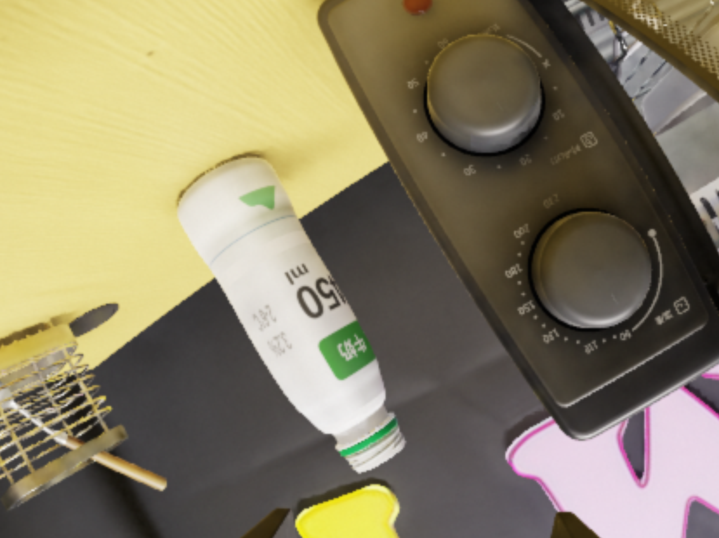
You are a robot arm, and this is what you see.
the spot at pixel 138,363 minus the wire basket at 30,349 depth - 20 inches.
farther object (the spot at pixel 79,184 | the spot at pixel 277,309) - The spot at pixel 277,309.
the spot at pixel 608,37 camera range - 14 inches.
depth order the spot at pixel 478,370 vs the white plastic bottle at 303,347 - farther - The spot at pixel 478,370.
depth reading for the spot at pixel 369,214 - 28 inches.
the spot at pixel 158,238 camera range - 15 inches.
